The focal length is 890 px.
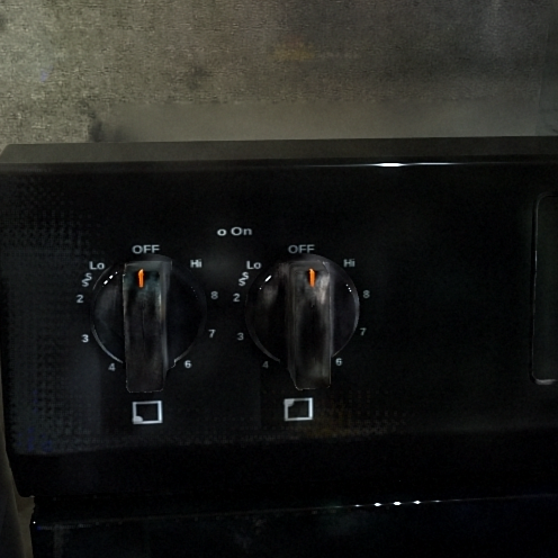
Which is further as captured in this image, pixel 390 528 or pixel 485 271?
pixel 390 528

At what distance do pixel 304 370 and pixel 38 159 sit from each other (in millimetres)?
159

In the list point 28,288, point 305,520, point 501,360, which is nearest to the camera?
point 28,288

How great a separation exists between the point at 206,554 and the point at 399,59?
0.301 m

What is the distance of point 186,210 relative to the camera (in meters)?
0.420

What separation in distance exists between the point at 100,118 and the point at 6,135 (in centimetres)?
5.5

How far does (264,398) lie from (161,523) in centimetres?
10.2

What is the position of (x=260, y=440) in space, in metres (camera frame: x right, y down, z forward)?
(-0.009, 0.080, 0.446)

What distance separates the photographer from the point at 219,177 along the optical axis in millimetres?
418

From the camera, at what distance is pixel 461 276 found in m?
0.438

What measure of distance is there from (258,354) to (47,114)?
19.4 cm

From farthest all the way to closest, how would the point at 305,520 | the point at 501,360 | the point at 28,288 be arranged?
the point at 305,520 > the point at 501,360 > the point at 28,288

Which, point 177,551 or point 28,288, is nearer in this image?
point 28,288

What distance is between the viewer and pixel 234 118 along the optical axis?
521 millimetres

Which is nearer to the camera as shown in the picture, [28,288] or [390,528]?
[28,288]

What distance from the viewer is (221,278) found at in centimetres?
42.8

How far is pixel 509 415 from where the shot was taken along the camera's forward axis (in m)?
0.455

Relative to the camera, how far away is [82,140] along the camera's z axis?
51.8 centimetres

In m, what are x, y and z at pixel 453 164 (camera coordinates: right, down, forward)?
(0.084, -0.055, 0.427)

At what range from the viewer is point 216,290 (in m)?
0.429

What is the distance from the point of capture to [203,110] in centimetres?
51.7

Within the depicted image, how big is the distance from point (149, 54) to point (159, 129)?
0.045 meters

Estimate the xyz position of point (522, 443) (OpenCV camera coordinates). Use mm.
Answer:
(127, 85, 466)
